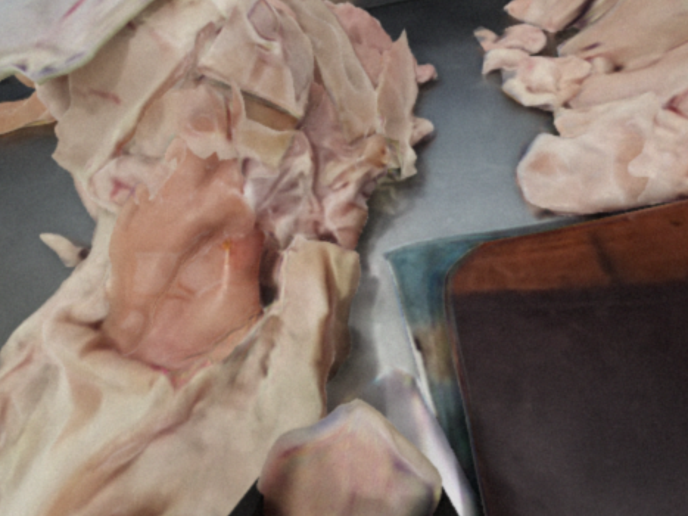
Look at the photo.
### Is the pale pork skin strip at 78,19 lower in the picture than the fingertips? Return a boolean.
false

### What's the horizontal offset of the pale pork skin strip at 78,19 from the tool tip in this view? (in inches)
left 5.7

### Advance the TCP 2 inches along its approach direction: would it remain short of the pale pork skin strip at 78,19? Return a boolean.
true

